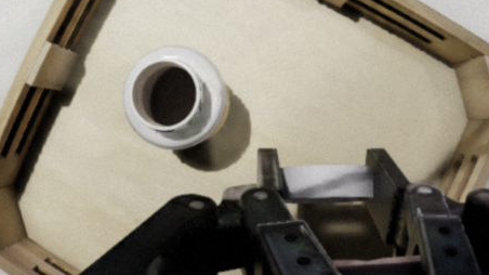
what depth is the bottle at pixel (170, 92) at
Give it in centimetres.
29.9 cm.
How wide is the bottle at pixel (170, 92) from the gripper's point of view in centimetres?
5.5 cm.
